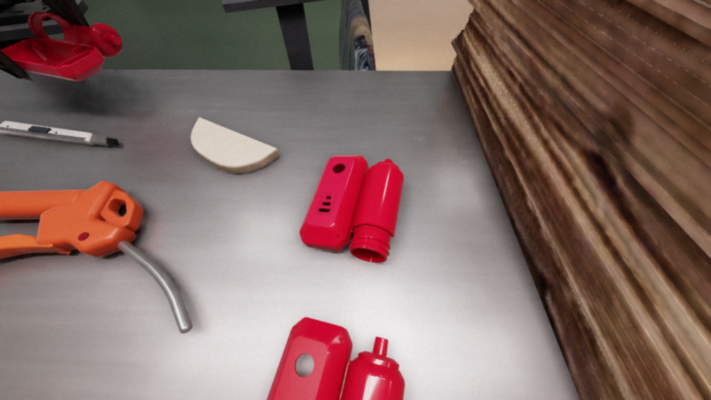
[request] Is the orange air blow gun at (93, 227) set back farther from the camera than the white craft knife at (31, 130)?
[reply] No
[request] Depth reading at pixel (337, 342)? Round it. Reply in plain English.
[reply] It's 6 inches away.
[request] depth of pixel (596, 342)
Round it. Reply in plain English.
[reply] Its depth is about 5 inches.
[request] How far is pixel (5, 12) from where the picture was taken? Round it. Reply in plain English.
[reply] I'd say 15 inches.
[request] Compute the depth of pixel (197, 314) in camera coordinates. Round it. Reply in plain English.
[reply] 7 inches from the camera.
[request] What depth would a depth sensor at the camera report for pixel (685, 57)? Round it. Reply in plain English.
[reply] Around 4 inches.
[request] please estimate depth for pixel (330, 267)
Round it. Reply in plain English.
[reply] Somewhere near 7 inches.
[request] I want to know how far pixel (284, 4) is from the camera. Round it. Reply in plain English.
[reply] Around 17 inches.
